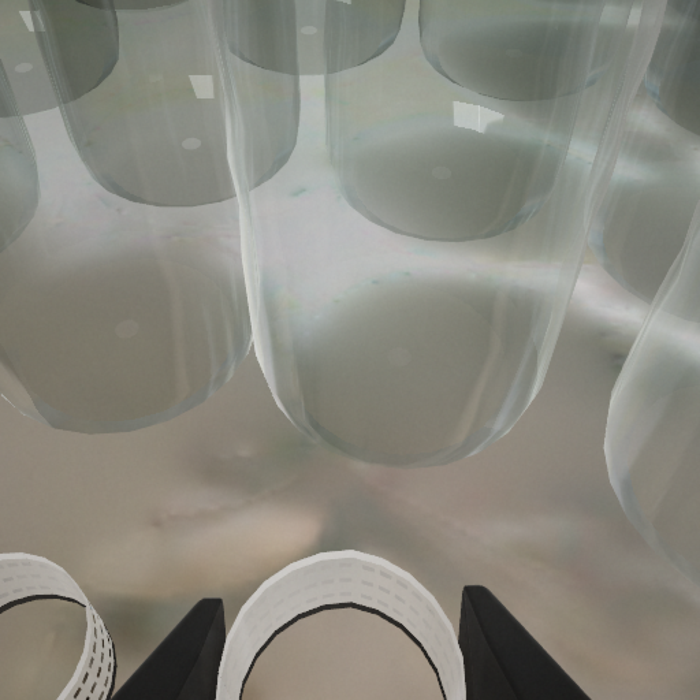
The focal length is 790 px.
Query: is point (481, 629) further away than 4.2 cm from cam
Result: yes
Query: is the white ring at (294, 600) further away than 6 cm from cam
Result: yes
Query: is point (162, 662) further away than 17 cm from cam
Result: no
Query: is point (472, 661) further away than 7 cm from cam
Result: yes
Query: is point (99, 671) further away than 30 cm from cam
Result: no
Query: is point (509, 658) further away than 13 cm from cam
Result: no
